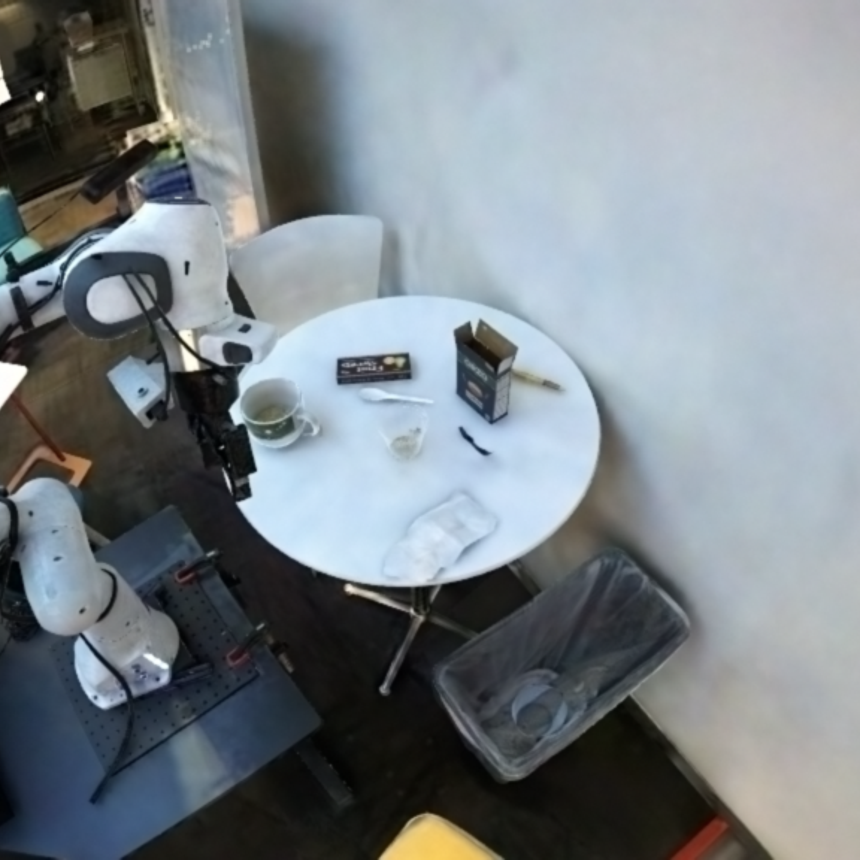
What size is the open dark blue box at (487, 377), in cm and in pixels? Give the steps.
Actual size ≈ 19.7 cm
Opposite edges: (484, 321), (490, 424)
Apparent size = sqrt((490 - 484)^2 + (424 - 321)^2) = 103 px
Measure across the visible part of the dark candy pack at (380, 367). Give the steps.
Actual size ≈ 15.2 cm
Opposite edges: (337, 371), (410, 365)
Apparent size = sqrt((410 - 337)^2 + (371 - 365)^2) = 73 px
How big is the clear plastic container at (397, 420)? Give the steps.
Actual size ≈ 9.7 cm
Opposite edges: (392, 404), (419, 450)
Apparent size = sqrt((419 - 392)^2 + (450 - 404)^2) = 53 px
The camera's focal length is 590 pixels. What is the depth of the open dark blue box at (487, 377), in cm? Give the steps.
Depth = focal length * actual size / apparent size = 590 * 19.7 / 103 = 112.8 cm
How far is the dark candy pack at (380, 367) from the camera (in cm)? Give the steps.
Depth = focal length * actual size / apparent size = 590 * 15.2 / 73 = 122.8 cm
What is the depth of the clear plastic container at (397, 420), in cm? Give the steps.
Depth = focal length * actual size / apparent size = 590 * 9.7 / 53 = 108.0 cm
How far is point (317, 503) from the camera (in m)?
1.009
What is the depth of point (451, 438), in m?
1.114
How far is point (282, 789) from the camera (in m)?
1.539
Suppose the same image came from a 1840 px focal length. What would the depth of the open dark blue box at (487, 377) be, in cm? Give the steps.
Depth = focal length * actual size / apparent size = 1840 * 19.7 / 103 = 351.9 cm
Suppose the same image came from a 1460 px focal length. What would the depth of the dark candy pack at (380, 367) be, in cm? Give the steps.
Depth = focal length * actual size / apparent size = 1460 * 15.2 / 73 = 304.0 cm
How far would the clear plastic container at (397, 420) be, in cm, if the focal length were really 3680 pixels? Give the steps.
Depth = focal length * actual size / apparent size = 3680 * 9.7 / 53 = 673.5 cm
